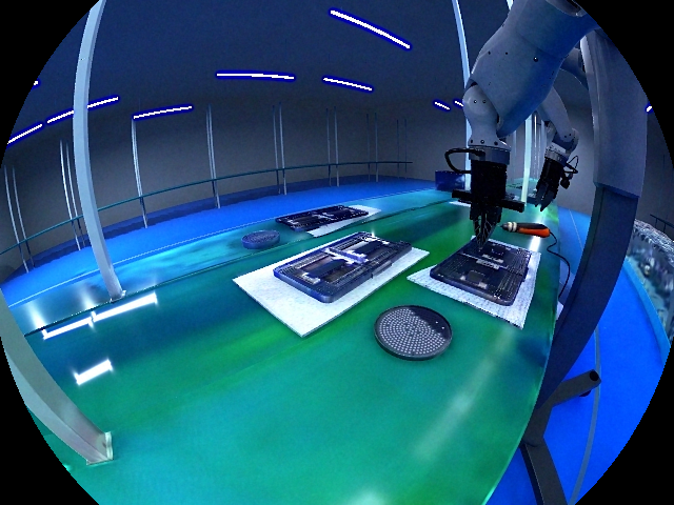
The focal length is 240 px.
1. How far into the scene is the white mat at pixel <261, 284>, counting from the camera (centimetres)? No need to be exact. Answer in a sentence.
The distance from the camera to the white mat at pixel <261, 284> is 40cm.
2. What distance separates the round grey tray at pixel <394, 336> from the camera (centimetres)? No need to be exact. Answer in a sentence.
In camera coordinates, the round grey tray at pixel <394, 336> has a depth of 27cm.
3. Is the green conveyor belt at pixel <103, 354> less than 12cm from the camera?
no
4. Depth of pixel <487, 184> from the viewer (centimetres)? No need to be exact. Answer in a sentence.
The distance from the camera to pixel <487, 184> is 33cm.
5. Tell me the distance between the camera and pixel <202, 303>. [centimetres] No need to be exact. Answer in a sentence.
The photo places pixel <202, 303> at a depth of 35cm.
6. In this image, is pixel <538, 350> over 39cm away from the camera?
no
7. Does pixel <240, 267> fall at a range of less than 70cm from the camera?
yes
